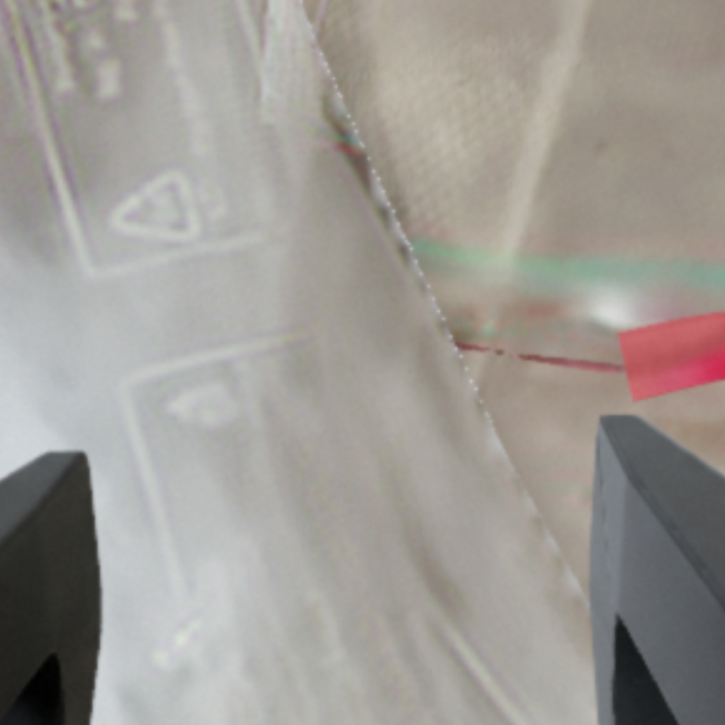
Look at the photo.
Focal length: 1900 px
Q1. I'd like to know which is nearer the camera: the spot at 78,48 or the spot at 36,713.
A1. the spot at 36,713

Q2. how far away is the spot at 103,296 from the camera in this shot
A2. approximately 246 millimeters

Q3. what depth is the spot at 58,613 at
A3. approximately 118 millimeters

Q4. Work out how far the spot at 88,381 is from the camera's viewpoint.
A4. approximately 245 millimeters

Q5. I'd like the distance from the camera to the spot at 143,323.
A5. approximately 246 millimeters

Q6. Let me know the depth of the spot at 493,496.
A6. approximately 240 millimeters

